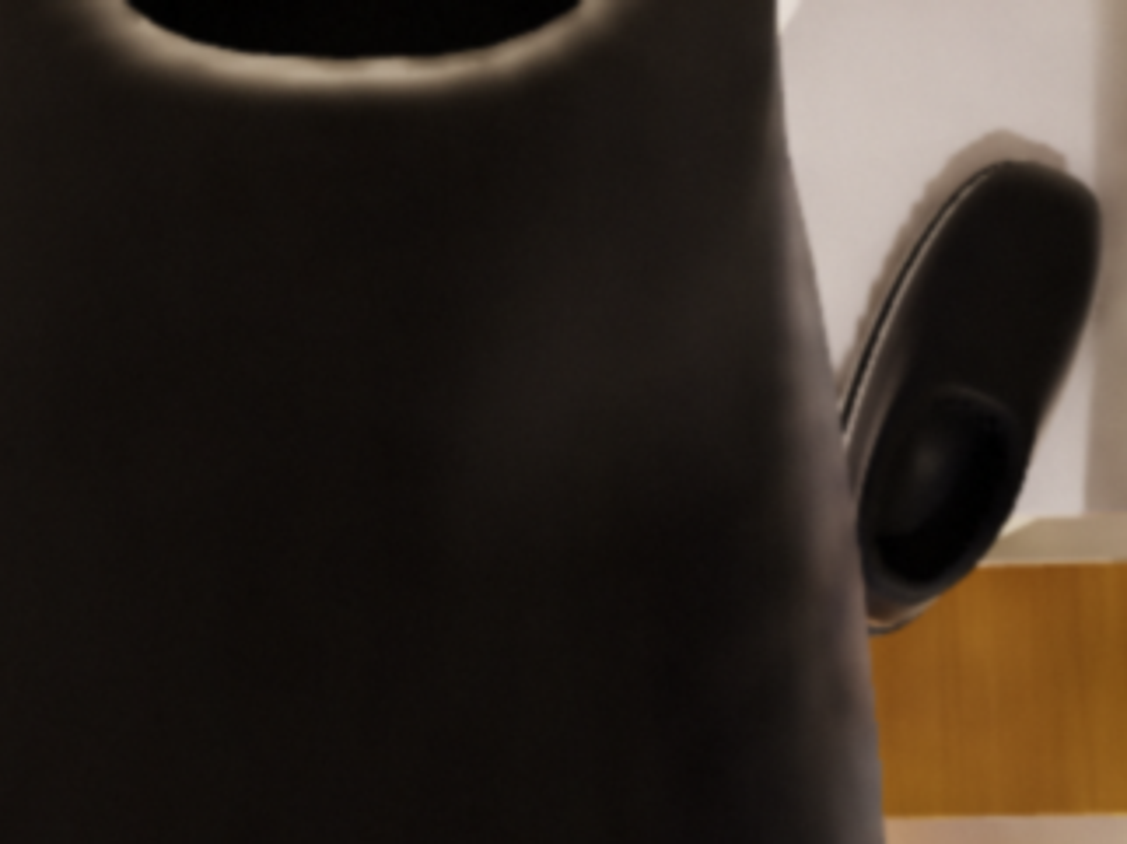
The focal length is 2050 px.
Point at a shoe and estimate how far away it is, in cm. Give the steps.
Position in the image: (950, 306)
Endpoints: (857, 355), (1046, 439)
Size in the image = √((1046 - 857)² + (439 - 355)²) = 207 px
Physical size ≈ 9.2 cm
Distance = focal length · physical size / size in the image = 2050 · 9.2 / 207 = 91.1 cm
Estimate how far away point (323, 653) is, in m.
0.127
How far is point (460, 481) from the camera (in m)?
0.131
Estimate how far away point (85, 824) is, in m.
0.123
